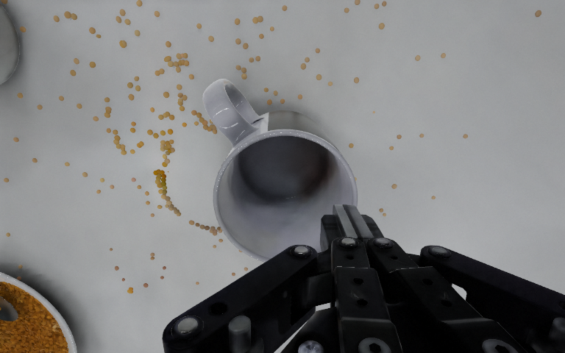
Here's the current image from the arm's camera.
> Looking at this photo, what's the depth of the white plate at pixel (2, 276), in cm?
~30.7cm
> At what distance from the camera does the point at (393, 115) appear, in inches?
~11.2in
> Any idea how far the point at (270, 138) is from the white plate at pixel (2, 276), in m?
~0.282m
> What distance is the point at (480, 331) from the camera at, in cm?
~7.2cm
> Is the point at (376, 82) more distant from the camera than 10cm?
Yes
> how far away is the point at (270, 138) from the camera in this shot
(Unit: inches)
~11.1in
